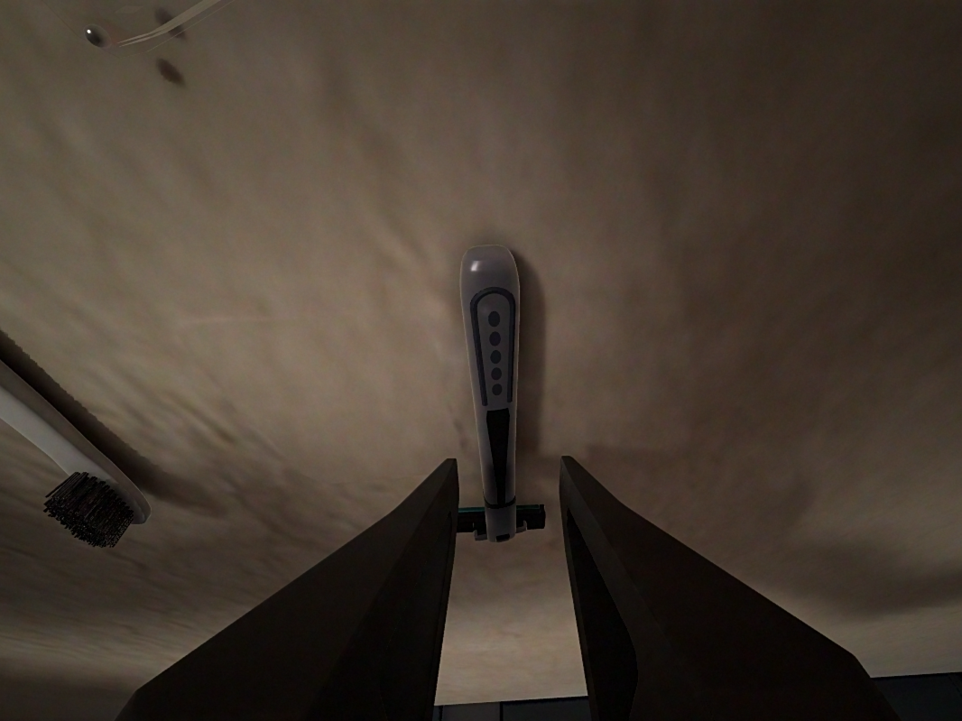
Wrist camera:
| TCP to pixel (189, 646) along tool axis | 8 centimeters |
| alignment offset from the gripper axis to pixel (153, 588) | 18 centimeters left, 10 centimeters down |
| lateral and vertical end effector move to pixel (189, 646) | 22 centimeters left, 21 centimeters down |
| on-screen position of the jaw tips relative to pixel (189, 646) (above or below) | above |
